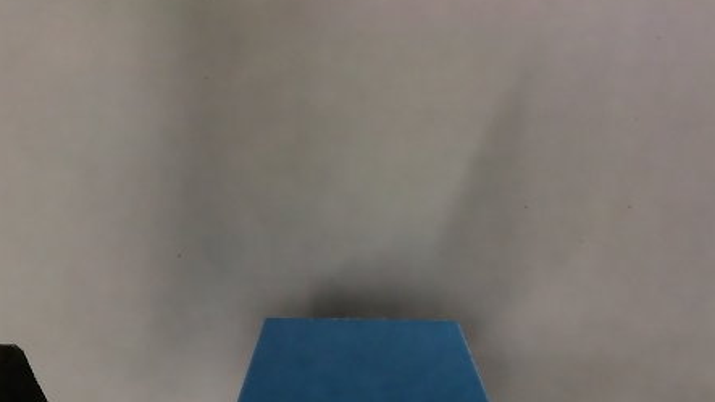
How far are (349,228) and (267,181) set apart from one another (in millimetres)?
26

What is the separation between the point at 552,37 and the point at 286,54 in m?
0.068

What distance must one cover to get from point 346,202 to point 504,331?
0.186 feet

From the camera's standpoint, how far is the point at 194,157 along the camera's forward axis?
0.173 meters

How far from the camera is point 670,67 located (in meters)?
0.170

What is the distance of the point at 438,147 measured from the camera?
174 mm

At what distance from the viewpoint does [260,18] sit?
166 millimetres

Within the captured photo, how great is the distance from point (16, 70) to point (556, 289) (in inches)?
6.13

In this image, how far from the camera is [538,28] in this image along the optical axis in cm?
16.8

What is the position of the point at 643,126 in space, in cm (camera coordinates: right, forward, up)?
(7.4, 17.3, 1.9)

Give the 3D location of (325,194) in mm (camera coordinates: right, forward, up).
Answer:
(-9, 176, 2)

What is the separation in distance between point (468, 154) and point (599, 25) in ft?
0.151

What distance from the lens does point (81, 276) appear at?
179 millimetres

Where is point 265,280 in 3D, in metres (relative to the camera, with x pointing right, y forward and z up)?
(-0.025, 0.180, -0.022)

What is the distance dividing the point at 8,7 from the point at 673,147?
177 millimetres

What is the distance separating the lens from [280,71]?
169 mm

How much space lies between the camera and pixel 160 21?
0.166 meters

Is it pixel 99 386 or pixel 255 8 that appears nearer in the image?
pixel 255 8

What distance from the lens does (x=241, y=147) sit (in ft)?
0.567
